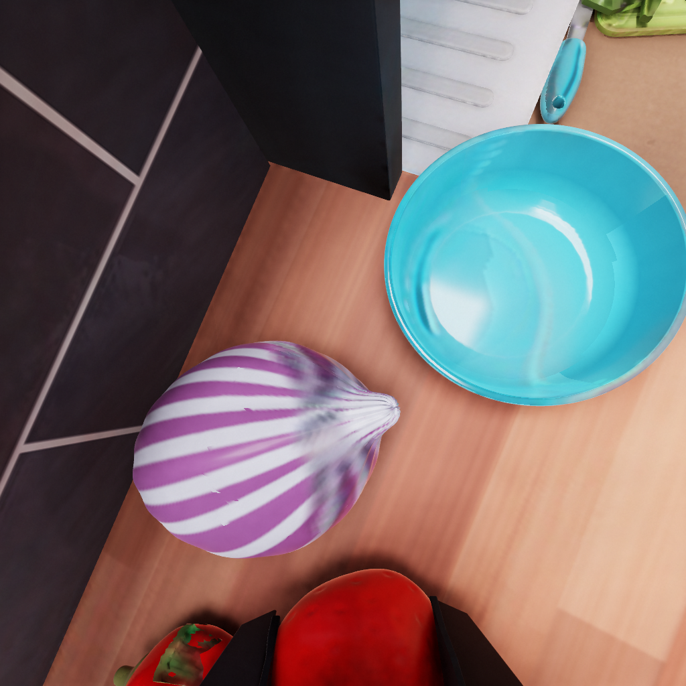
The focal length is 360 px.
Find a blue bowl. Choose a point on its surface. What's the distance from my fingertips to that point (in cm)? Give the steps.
Where the fingertips would meet: pixel (357, 644), depth ≈ 9.2 cm
Blue bowl: pixel (522, 308), depth ≈ 11.2 cm
Forward = object depth − fingertip depth = 11.2 − 9.2 = 2.0 cm
Right of the fingertips ≈ 5.2 cm
Down from the fingertips ≈ -8.8 cm
Distance = √(forward² + right² + down²) = √(2.0² + 5.2² + (-8.8)²) = 10.4 cm
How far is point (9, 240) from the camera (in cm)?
6.5
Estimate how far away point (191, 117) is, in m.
0.09
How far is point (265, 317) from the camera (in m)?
0.13
